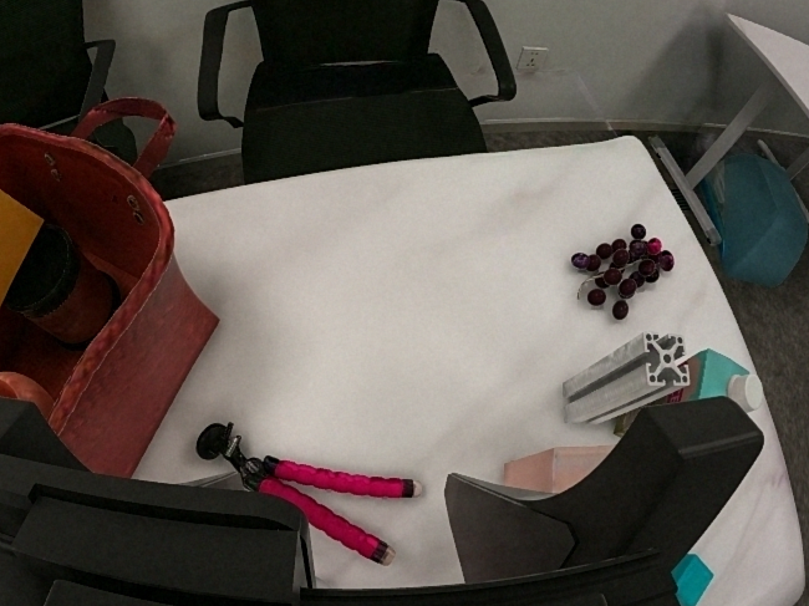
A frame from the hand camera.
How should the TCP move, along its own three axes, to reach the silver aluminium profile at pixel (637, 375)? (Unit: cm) right by 19.7 centimetres / down by 3.5 centimetres / forward by 10.2 centimetres
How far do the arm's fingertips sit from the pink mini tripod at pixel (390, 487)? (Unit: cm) 19.9 centimetres
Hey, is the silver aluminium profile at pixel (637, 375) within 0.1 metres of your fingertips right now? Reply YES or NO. NO
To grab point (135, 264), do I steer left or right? left
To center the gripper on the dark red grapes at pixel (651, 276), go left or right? right
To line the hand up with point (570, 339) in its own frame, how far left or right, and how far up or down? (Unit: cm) right by 21.4 centimetres / down by 8.7 centimetres
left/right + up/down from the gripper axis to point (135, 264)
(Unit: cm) left by 19.7 centimetres / down by 1.6 centimetres
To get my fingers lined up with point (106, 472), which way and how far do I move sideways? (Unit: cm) left by 18.7 centimetres
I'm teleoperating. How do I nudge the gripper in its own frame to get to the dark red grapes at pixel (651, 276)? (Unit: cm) right by 32.1 centimetres / down by 3.5 centimetres / forward by 26.6 centimetres
